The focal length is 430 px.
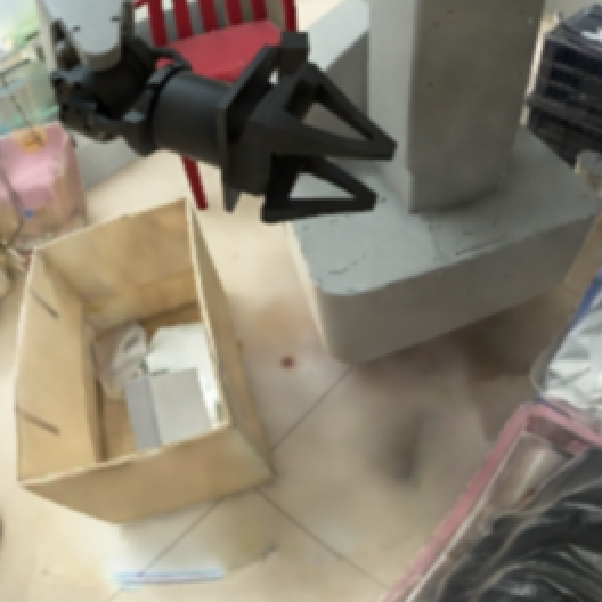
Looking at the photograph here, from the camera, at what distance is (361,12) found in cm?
58.1

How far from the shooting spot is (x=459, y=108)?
1.519 ft

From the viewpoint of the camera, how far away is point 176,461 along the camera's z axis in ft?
1.551

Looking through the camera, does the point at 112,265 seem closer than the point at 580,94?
Yes

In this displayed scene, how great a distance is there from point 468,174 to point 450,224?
3.13 inches

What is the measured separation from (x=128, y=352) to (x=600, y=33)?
1.367 metres

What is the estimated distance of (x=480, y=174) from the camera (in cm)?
56.4

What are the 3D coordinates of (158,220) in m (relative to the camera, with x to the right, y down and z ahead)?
(-0.241, -0.123, 0.681)

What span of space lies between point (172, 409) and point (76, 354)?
0.185 metres

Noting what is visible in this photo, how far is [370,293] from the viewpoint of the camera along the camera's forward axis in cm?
53.1

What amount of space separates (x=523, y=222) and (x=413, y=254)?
0.598ft

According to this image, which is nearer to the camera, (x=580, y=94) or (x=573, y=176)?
(x=573, y=176)

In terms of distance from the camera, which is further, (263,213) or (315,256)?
(315,256)

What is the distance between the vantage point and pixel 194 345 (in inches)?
30.81

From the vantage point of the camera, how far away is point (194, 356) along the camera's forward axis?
76.8 centimetres

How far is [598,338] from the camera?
13.86 inches

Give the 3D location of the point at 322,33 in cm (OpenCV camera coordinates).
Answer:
(1.9, -45.4, 62.9)
